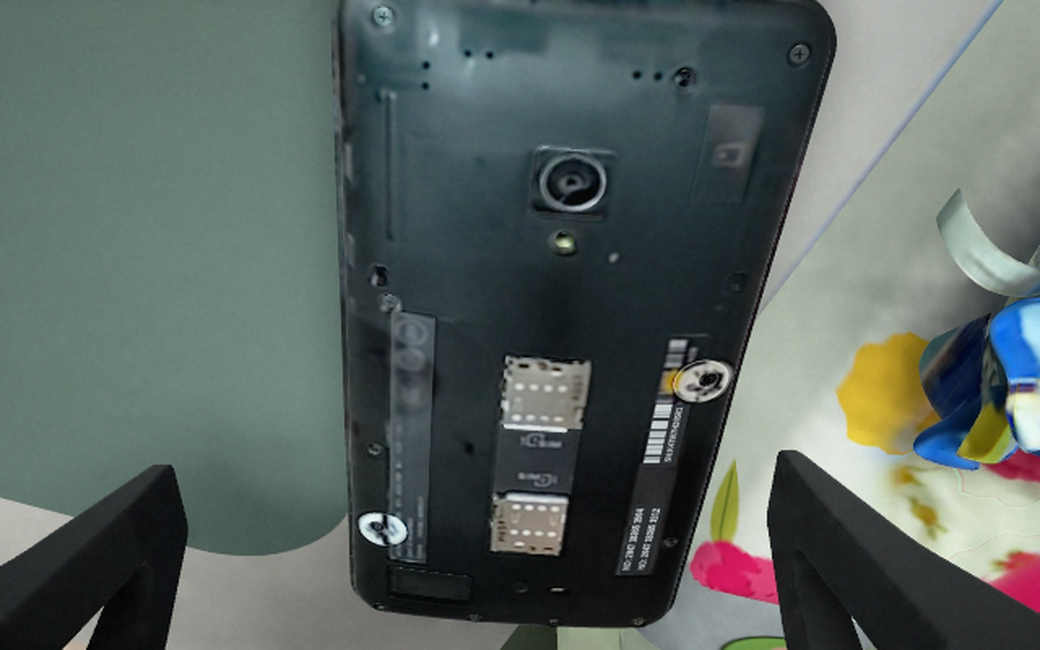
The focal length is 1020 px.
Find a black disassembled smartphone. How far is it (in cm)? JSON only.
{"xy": [632, 166], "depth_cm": 15.1}
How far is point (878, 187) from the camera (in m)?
0.417
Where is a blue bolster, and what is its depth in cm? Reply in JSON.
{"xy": [990, 416], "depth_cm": 27.4}
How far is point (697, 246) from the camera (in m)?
0.161
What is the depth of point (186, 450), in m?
0.202
